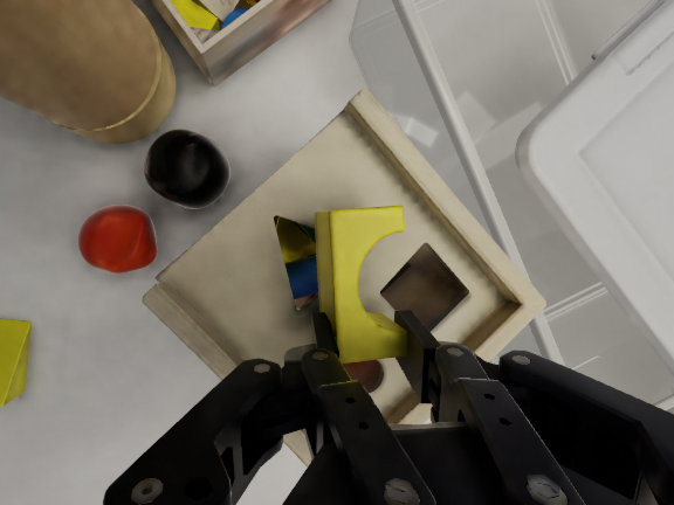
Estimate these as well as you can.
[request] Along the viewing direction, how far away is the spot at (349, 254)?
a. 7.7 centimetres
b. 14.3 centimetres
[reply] b
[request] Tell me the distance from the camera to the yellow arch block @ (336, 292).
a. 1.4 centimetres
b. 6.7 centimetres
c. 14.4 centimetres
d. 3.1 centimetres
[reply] c
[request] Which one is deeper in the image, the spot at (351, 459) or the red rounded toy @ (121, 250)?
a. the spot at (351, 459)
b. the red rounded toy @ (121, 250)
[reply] b
